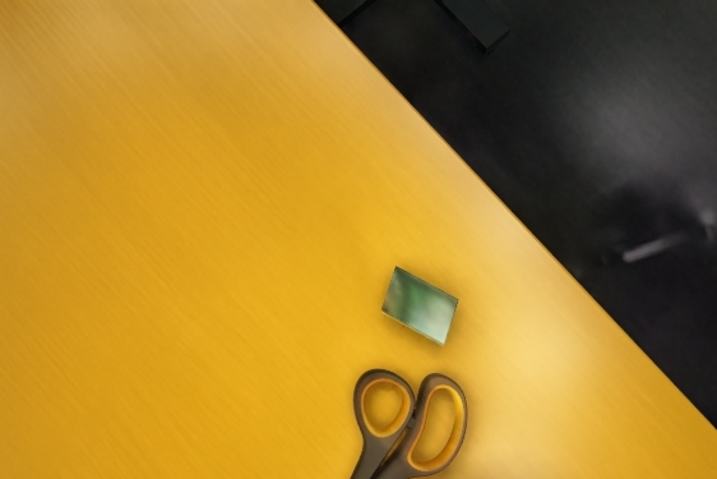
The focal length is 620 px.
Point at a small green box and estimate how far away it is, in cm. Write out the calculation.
Location: (412, 295)
Edge pixels: (387, 288), (451, 323)
Size in pixels = sqrt((451 - 387)**2 + (323 - 288)**2) = 73 px
Actual size ~ 5.0 cm
Distance from the camera = focal length * actual size / size in pixels = 620 * 5.0 / 73 = 42.5 cm
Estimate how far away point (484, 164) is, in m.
1.503
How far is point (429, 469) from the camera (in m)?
0.433
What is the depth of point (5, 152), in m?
0.477
